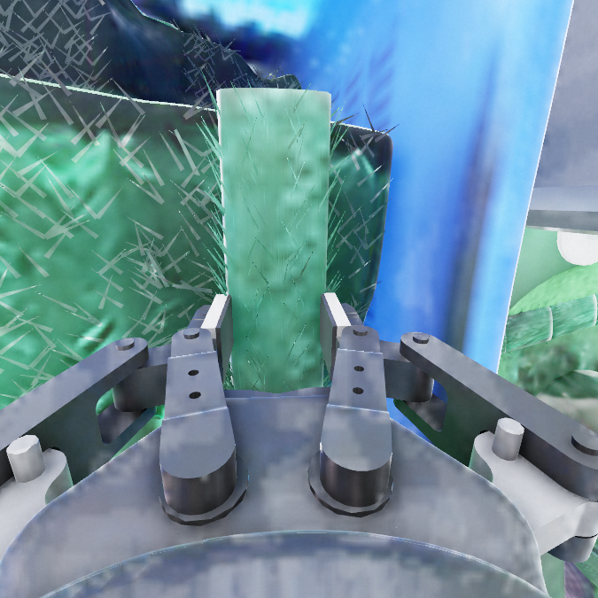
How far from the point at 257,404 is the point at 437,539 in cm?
4.3

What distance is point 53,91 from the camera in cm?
13.1

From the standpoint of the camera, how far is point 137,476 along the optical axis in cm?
6.4

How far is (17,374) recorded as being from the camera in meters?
0.150

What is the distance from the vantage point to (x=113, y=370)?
94mm

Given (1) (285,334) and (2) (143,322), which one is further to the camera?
(2) (143,322)

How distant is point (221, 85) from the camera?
32.2cm

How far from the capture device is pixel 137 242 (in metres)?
0.160

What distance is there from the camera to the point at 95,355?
0.100 m

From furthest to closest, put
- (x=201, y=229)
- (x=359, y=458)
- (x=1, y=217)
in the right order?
1. (x=201, y=229)
2. (x=1, y=217)
3. (x=359, y=458)

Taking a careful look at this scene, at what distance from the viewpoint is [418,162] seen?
0.178 meters

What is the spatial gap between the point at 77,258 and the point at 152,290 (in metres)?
0.035

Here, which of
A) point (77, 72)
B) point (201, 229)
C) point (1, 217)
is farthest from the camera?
point (77, 72)

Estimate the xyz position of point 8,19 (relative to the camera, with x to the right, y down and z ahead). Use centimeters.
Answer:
(-18.2, -17.5, 21.3)

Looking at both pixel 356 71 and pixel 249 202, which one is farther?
pixel 356 71

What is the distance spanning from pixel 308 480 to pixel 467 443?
50 mm

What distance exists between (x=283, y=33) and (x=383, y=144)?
0.221 m

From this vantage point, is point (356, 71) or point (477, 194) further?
point (356, 71)

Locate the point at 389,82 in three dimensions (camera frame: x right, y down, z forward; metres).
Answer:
(0.055, -0.132, 0.208)

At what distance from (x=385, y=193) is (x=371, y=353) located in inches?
4.79

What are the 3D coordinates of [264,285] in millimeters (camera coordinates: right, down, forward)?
(-14, -6, 147)

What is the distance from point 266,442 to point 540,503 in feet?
0.173

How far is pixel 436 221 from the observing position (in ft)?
0.536
